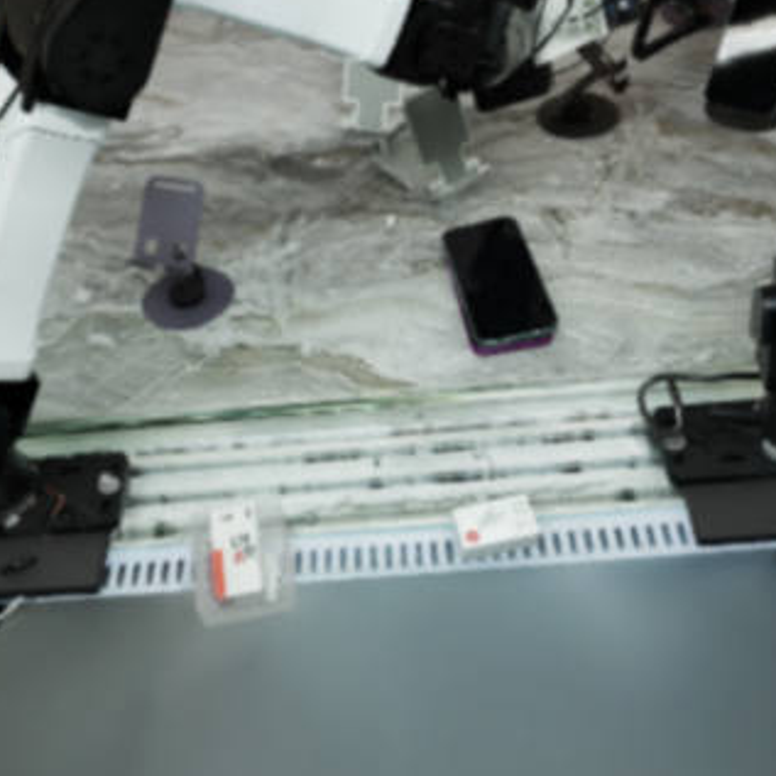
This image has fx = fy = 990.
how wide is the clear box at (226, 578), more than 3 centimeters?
Yep

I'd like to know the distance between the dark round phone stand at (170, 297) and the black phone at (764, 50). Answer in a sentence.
The distance of the dark round phone stand at (170, 297) from the black phone at (764, 50) is about 61.3 centimeters.

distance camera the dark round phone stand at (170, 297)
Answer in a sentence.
In camera coordinates, the dark round phone stand at (170, 297) has a depth of 91.2 centimeters.

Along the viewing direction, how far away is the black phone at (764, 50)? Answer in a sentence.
In camera coordinates, the black phone at (764, 50) has a depth of 94.7 centimeters.

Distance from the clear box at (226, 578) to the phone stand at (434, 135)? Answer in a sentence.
The clear box at (226, 578) lies at a distance from the phone stand at (434, 135) of about 48.6 centimeters.

